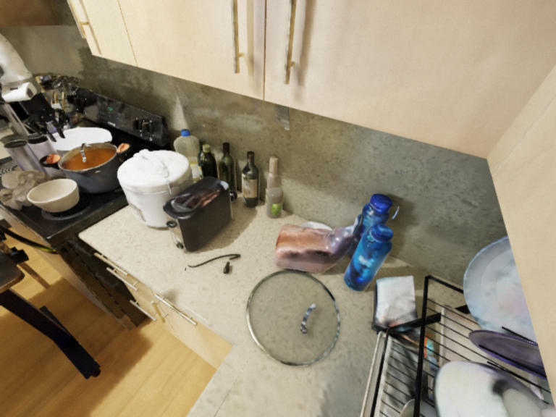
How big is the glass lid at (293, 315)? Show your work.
Real size ≈ 29.9 cm
Endpoints: (293, 270), (293, 366)
Apparent size = 366 - 270 = 96 px
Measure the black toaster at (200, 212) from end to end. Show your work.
Real size ≈ 27.2 cm
Endpoints: (170, 233), (230, 193)
Apparent size = sqrt((230 - 170)^2 + (233 - 193)^2) = 72 px
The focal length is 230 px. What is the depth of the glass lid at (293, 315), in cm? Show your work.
Depth = focal length * real size / apparent size = 230 * 29.9 / 96 = 71.6 cm
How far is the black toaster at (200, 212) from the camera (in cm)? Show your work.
Depth = focal length * real size / apparent size = 230 * 27.2 / 72 = 86.9 cm
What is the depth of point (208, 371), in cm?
133.9
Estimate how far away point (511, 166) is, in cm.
30.3
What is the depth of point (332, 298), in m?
0.80
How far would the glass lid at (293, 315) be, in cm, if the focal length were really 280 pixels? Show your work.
Depth = focal length * real size / apparent size = 280 * 29.9 / 96 = 87.2 cm
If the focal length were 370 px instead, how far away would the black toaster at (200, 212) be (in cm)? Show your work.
Depth = focal length * real size / apparent size = 370 * 27.2 / 72 = 139.8 cm
